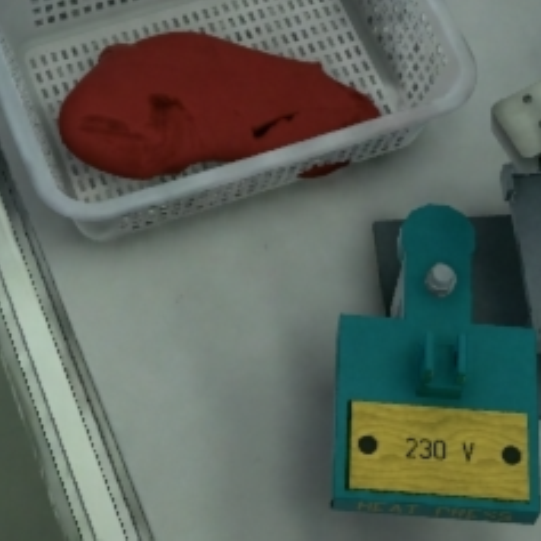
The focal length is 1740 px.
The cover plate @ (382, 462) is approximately 2 inches in width.
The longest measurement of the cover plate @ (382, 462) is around 5 inches.
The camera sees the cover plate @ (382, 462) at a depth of 44 inches.
